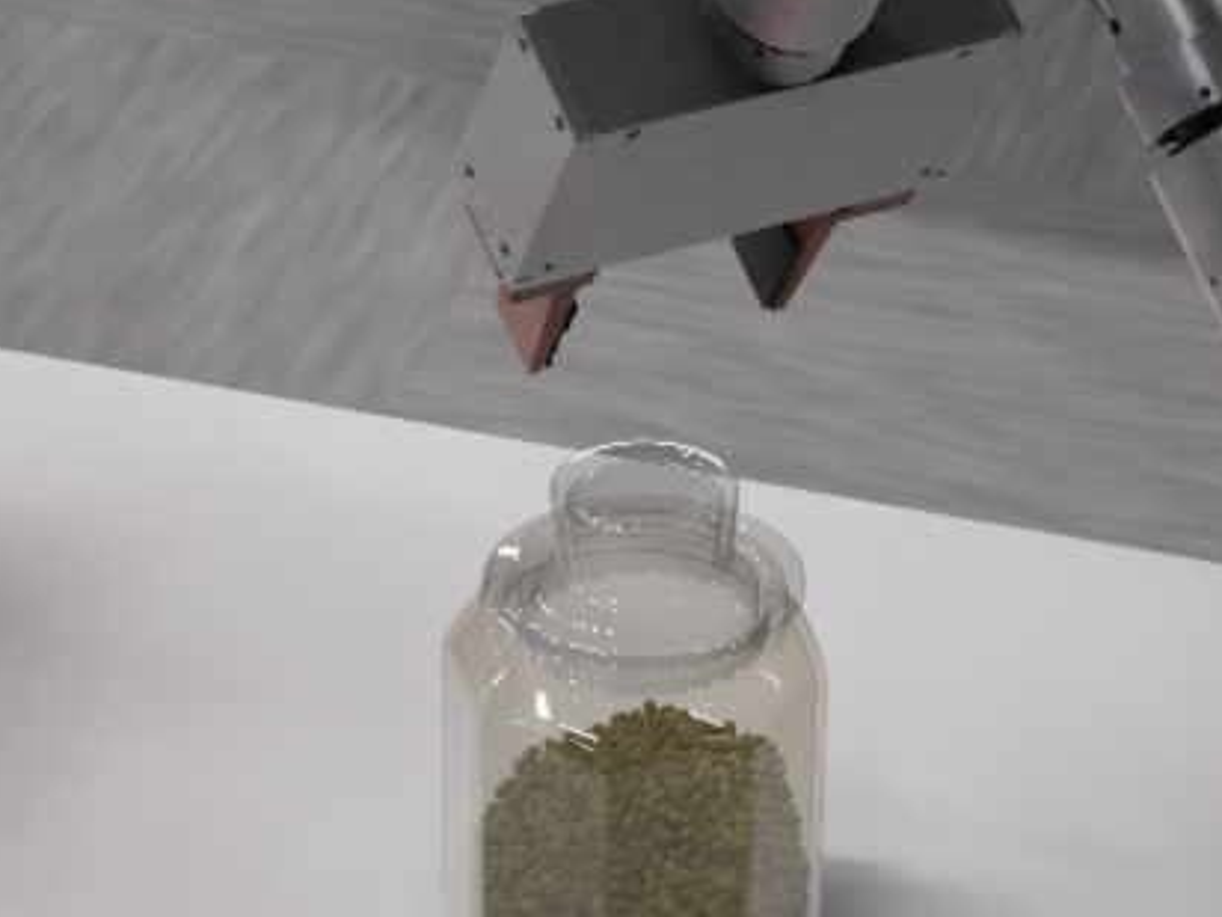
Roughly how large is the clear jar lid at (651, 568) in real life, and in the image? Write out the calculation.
True size ≈ 8.3 cm
Opposite edges: (547, 673), (738, 482)
Apparent size = √((738 − 547)² + (673 − 482)²) = 270 px
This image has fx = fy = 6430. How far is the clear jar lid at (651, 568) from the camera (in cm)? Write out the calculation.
Depth = focal length × true size ÷ apparent size = 6430 × 8.3 ÷ 270 = 197.7 cm
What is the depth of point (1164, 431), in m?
3.75
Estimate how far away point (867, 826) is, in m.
2.15
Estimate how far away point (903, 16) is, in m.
1.82
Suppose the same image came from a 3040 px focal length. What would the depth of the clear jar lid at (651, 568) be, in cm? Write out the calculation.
Depth = focal length × true size ÷ apparent size = 3040 × 8.3 ÷ 270 = 93.5 cm
